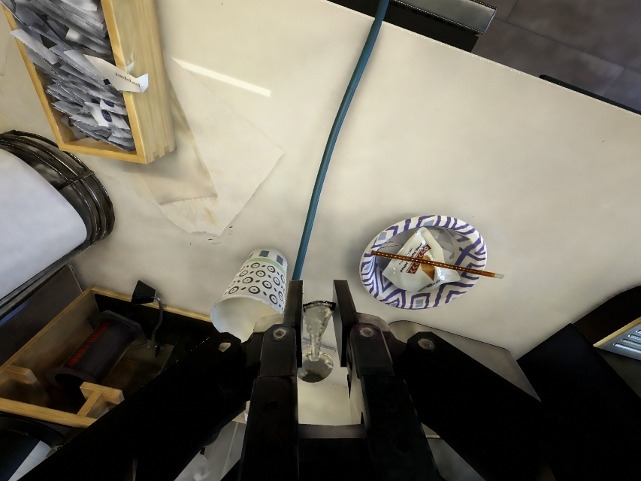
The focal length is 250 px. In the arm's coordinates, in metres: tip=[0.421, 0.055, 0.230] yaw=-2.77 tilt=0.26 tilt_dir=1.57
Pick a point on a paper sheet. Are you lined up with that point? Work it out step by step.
Paper sheet: at (204, 161)
Going straight down, the gripper lands at: (326, 172)
Offset right in the image ≈ -0.148 m
Offset up in the image ≈ 0.007 m
Image right, in the arm's axes = (cos(yaw), sin(yaw)) = (cos(-2.77), sin(-2.77)) = (-0.932, -0.363)
Image up, in the arm's axes = (-sin(yaw), cos(yaw)) = (0.363, -0.932)
Move = offset right × image right + offset up × image up = -0.148 × (-0.932, -0.363) + 0.007 × (0.363, -0.932) = (0.140, 0.047) m
Target = tip + move = (0.421, 0.055) + (0.140, 0.047) = (0.561, 0.102) m
Length of the move = √(0.140² + 0.047²) = 0.148 m
Lined up (within 0.02 m)? 0.148 ≥ 0.02, so no
